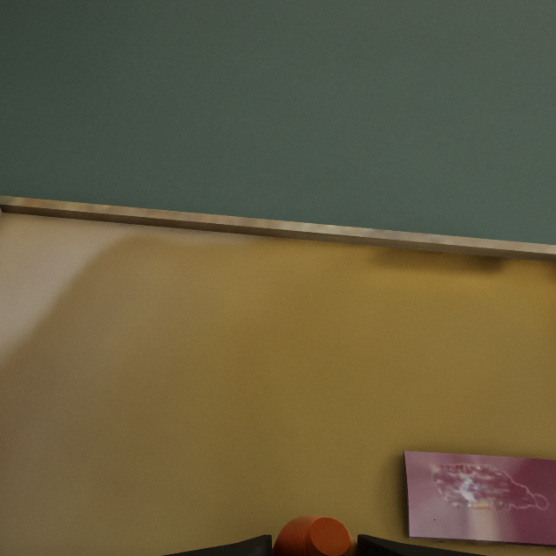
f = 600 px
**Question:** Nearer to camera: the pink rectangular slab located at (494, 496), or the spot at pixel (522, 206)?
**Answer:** The pink rectangular slab located at (494, 496).

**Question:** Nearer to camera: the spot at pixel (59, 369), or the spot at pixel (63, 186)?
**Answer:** The spot at pixel (59, 369).

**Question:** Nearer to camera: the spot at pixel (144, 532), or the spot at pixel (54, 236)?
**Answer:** The spot at pixel (144, 532).

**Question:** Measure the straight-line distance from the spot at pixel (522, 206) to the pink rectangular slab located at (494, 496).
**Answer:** Roughly 249 millimetres.

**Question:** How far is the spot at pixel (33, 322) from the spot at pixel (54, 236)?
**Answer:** Roughly 53 millimetres.

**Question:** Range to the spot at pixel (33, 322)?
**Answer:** Roughly 274 millimetres.

